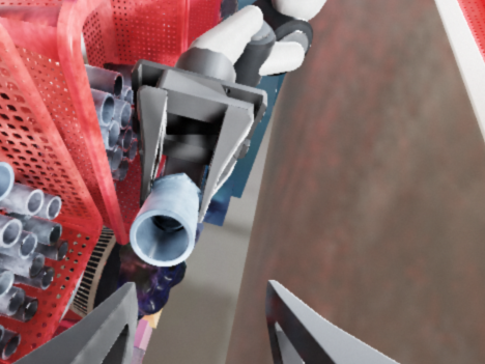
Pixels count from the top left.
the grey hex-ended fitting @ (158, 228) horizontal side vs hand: Left
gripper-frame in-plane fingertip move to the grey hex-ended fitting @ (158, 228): 2.7 cm to the left / 1.5 cm down
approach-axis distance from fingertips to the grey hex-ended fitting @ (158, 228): 7.5 cm
